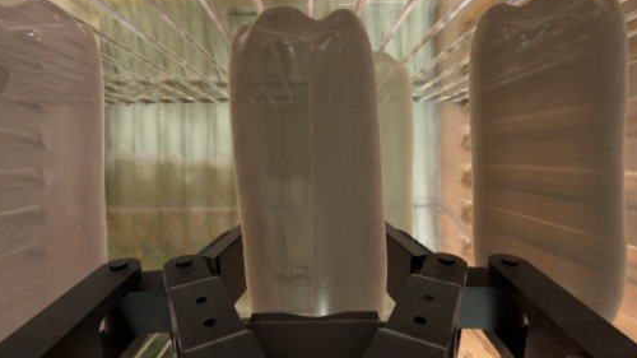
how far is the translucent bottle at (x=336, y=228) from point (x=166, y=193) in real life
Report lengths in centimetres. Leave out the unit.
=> 42.2
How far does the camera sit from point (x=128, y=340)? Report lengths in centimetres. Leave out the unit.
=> 10.5
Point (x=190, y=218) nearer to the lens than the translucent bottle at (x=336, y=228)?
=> no
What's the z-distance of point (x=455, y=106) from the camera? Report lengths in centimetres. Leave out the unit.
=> 42.3
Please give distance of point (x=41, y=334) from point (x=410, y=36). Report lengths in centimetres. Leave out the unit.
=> 47.9
